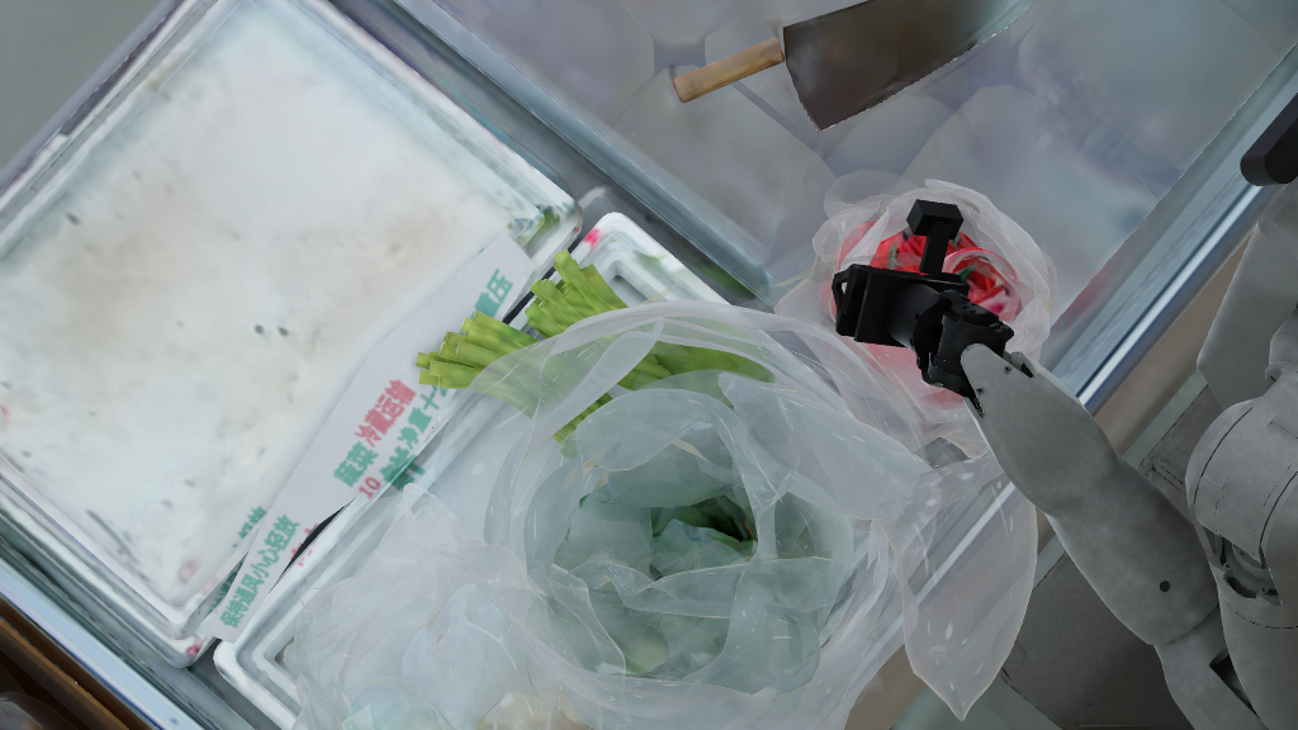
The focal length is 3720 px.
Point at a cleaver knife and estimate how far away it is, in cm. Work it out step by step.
Pixel: (837, 81)
Edge pixels: (837, 10), (880, 102)
Size in pixels = √((880 - 837)² + (102 - 10)²) = 102 px
Real size ≈ 10.8 cm
Depth = focal length × real size / size in pixels = 3720 × 10.8 / 102 = 393.9 cm
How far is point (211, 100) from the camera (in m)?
3.77
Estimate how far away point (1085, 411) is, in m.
3.27
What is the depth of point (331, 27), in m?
3.77
